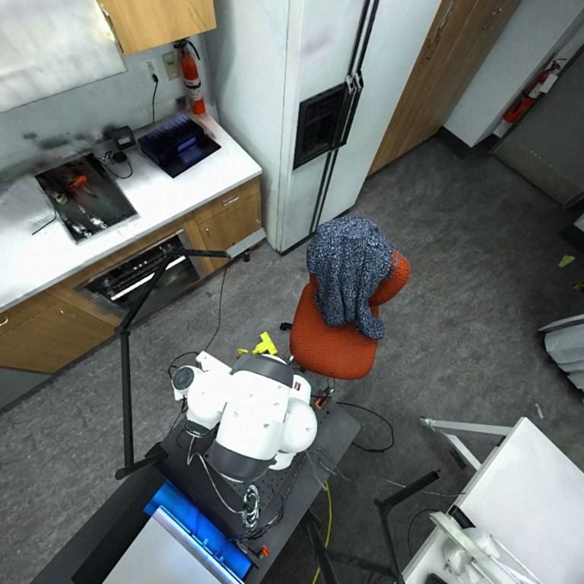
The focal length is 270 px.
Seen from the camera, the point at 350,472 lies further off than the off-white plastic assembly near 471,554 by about 83 centimetres.
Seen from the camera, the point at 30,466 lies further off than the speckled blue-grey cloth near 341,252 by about 39 centimetres.
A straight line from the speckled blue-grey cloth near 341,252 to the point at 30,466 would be 221 centimetres long.
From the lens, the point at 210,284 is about 216 centimetres away.
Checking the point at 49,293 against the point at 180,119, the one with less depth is the point at 49,293.
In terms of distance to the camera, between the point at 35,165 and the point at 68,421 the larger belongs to the point at 68,421.
